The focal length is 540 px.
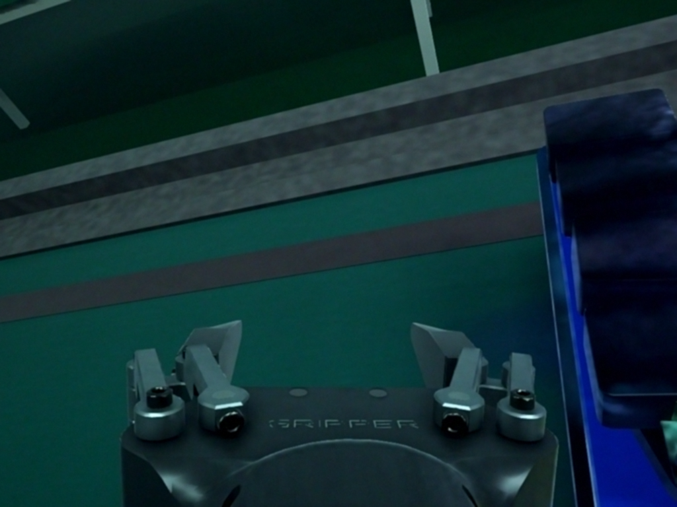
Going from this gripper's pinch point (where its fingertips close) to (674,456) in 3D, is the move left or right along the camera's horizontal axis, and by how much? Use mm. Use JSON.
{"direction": "right", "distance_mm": 135}

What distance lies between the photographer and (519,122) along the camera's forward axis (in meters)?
0.527

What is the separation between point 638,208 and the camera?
0.894 ft

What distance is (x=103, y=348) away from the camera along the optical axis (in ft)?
1.634

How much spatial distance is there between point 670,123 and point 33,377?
0.537 m

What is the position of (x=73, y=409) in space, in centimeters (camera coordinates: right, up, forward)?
(-22.5, -13.2, 46.0)

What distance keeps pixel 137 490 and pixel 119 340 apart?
425 millimetres

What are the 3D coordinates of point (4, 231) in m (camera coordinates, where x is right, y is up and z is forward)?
(-0.424, 0.028, 0.691)

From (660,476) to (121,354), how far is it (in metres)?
0.415

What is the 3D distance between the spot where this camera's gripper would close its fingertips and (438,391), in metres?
0.112

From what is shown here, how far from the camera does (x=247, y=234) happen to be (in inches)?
21.37

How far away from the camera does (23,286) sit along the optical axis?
60.1 cm

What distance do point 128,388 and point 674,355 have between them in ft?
0.667

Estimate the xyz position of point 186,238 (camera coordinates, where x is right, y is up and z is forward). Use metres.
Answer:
(-0.159, 0.016, 0.568)

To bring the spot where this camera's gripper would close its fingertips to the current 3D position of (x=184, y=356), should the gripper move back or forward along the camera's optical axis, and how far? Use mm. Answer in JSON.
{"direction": "back", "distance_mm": 74}

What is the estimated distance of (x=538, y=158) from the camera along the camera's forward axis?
33.2cm

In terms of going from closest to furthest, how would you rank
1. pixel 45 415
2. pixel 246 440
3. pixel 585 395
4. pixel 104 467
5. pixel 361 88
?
pixel 246 440
pixel 585 395
pixel 104 467
pixel 45 415
pixel 361 88

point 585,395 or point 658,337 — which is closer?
point 658,337

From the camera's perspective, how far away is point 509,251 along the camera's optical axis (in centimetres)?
43.0

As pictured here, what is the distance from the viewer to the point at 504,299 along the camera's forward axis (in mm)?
403

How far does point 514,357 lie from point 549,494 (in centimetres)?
4.0

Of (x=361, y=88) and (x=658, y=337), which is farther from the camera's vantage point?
(x=361, y=88)

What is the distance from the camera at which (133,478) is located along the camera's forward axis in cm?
10.8

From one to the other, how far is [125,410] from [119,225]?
0.797ft

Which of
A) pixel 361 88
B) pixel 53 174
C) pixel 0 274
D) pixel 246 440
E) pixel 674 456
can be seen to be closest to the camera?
pixel 246 440

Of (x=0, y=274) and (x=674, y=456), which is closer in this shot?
(x=674, y=456)

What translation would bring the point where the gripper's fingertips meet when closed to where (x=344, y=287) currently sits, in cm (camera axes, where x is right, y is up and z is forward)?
(1.0, 0.2, 22.6)
